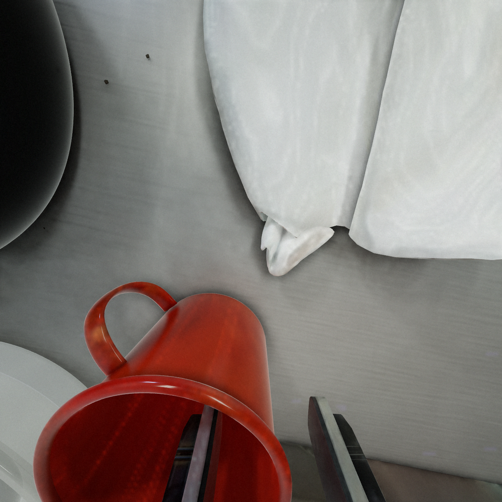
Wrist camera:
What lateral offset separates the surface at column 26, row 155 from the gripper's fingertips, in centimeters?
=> Something like 10.9 centimeters to the left.
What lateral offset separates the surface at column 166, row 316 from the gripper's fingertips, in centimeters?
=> Something like 5.7 centimeters to the left.
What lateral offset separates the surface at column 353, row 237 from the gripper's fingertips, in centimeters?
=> Something like 5.2 centimeters to the right.
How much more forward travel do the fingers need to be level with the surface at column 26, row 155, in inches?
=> 0.8 inches forward.
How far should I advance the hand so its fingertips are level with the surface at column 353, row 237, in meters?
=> Around 0.035 meters to go.
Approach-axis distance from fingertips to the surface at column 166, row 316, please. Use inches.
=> Approximately 1.1 inches.
